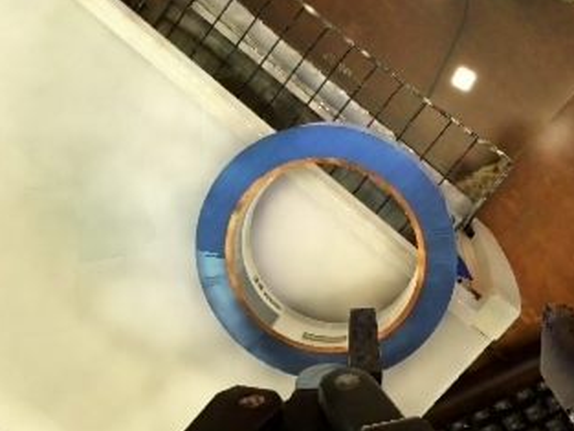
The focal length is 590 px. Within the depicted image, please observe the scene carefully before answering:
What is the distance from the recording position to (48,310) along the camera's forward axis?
0.31m

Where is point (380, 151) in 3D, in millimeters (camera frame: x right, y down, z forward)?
(38, -26, 229)

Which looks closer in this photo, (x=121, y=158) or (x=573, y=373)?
(x=573, y=373)

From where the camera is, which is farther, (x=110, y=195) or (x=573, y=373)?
(x=110, y=195)

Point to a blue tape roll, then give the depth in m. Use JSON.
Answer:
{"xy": [431, 217], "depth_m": 0.230}

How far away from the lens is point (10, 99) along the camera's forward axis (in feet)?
0.95

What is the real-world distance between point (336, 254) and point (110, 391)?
0.438ft

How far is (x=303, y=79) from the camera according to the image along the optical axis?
42.7cm

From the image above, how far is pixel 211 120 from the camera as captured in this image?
0.887ft

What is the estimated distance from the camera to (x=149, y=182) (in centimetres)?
28.4

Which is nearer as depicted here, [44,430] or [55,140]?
[55,140]

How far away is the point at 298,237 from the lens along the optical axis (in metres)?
0.27

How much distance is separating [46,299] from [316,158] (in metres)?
0.16

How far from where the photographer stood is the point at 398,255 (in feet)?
0.86

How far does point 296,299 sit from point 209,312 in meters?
0.04

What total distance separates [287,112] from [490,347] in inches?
9.61

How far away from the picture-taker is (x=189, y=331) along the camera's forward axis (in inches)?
11.64

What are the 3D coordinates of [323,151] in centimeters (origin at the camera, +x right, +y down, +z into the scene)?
(1.6, -2.6, 23.5)
